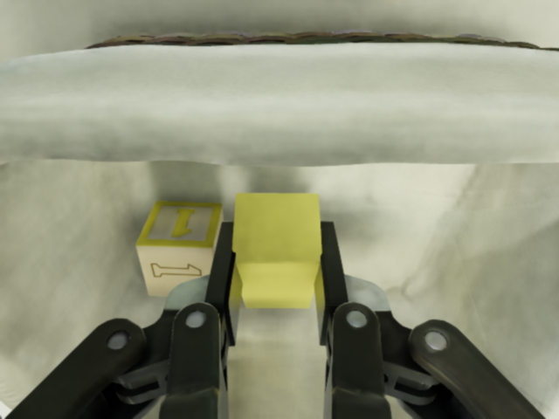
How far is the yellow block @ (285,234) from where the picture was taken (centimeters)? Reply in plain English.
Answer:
The yellow block @ (285,234) appears at a camera distance of 12.0 cm.
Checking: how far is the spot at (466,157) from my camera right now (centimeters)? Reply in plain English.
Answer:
The estimated depth of the spot at (466,157) from the camera is 6.0 cm.
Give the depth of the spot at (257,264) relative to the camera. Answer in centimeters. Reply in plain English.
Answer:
The spot at (257,264) sits 11.7 cm from the camera.
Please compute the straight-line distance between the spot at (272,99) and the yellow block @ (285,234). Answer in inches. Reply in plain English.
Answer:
The vector from the spot at (272,99) to the yellow block @ (285,234) has a length of 2.5 in.
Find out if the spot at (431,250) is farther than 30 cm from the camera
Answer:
no
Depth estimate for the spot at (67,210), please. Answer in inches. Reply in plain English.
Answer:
Looking through the camera, the spot at (67,210) is about 4.9 in away.
